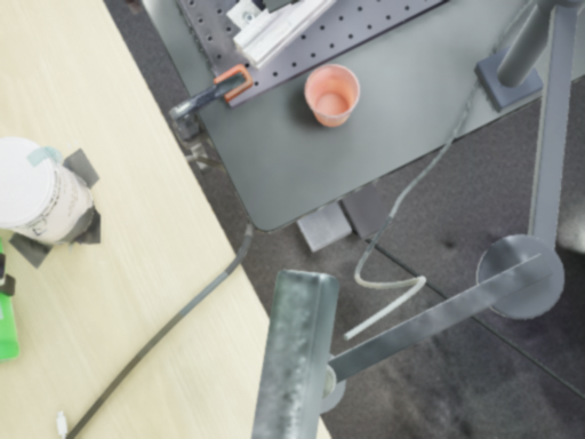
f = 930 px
> For the log: distance between the black tape at pixel (x=25, y=244) and the surface at (x=504, y=405)?
105.1 centimeters
> What is the direct line distance between the black cable at pixel (x=149, y=343) and the pinkish-orange cup at pixel (x=338, y=95)?
36.9 centimeters
> camera distance: the surface at (x=26, y=214) less than the pinkish-orange cup at pixel (x=338, y=95)?
yep
> in the picture how much farther away the surface at (x=504, y=405) is than the black cable at pixel (x=149, y=343)
74.0 centimeters
> What depth does the camera see the black tape at pixel (x=25, y=244) at?
110.1 centimeters
> So how far is the surface at (x=266, y=322) from the surface at (x=155, y=109)?
28.9 centimeters
> Is the surface at (x=554, y=209) nearer than 40 centimeters to the camera or not?
nope
> What distance separates the surface at (x=447, y=178) from the camera?
185.9 centimeters
